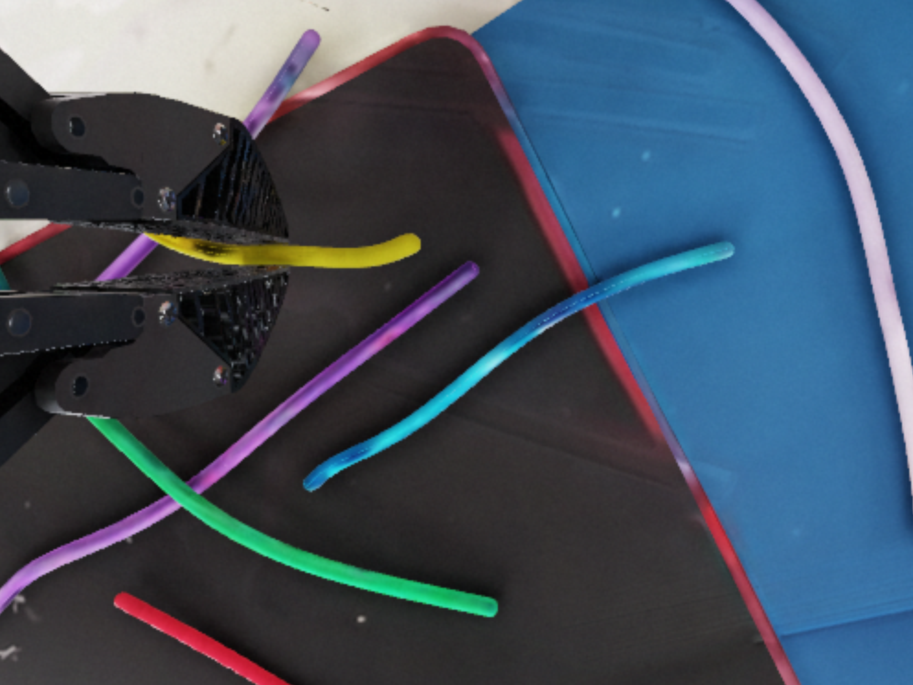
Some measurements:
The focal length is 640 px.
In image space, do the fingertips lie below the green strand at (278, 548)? No
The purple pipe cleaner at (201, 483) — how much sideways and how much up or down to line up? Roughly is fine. Left 4 centimetres and down 8 centimetres
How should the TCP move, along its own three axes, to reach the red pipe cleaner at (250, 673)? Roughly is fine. Left 3 centimetres, down 16 centimetres and forward 4 centimetres
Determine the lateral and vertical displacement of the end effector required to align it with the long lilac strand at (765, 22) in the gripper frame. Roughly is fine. Right 15 centimetres and up 8 centimetres
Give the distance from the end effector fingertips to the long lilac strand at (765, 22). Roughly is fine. 18 centimetres
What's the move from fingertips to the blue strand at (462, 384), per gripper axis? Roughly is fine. Right 5 centimetres, down 5 centimetres and forward 3 centimetres
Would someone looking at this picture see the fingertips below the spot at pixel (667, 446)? No
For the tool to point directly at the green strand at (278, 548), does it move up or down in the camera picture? Down
